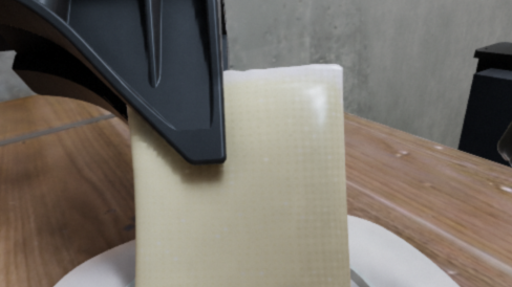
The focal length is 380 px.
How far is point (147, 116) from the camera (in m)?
0.129
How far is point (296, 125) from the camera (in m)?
0.130
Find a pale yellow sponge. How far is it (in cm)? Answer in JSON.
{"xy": [244, 283], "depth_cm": 13.0}
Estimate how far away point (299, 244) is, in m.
0.129
